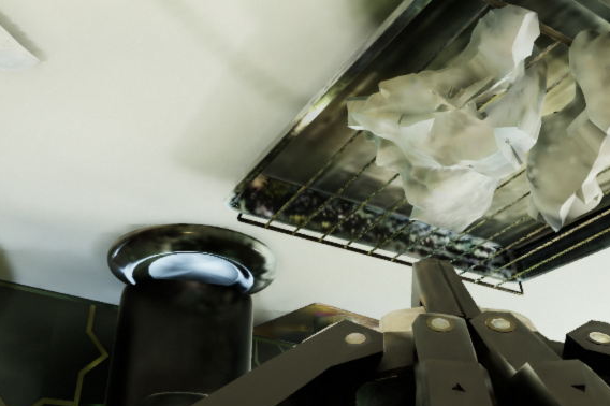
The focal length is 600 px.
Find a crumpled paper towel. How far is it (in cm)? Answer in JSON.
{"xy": [456, 163], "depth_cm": 28.2}
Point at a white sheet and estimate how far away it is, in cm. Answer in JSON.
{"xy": [10, 52], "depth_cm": 29.3}
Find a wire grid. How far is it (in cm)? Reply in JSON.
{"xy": [311, 238], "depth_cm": 44.3}
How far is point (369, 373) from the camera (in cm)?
11.3
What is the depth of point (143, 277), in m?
0.553
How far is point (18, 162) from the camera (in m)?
0.408
